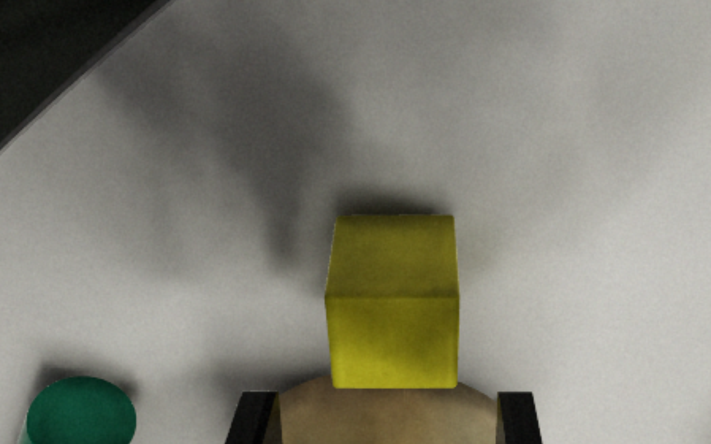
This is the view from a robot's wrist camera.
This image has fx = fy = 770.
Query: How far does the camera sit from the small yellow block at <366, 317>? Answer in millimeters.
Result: 173 millimetres.
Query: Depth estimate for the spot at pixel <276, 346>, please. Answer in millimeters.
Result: 224 millimetres.
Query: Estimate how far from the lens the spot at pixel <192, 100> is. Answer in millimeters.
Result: 177 millimetres.
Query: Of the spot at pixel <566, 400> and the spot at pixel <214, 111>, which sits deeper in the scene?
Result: The spot at pixel <566, 400>.
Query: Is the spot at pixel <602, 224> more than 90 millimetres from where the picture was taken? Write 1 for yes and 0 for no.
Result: 1
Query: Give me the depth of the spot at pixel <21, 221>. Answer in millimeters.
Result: 202 millimetres.
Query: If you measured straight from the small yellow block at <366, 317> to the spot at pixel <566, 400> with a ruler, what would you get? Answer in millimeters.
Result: 90 millimetres.
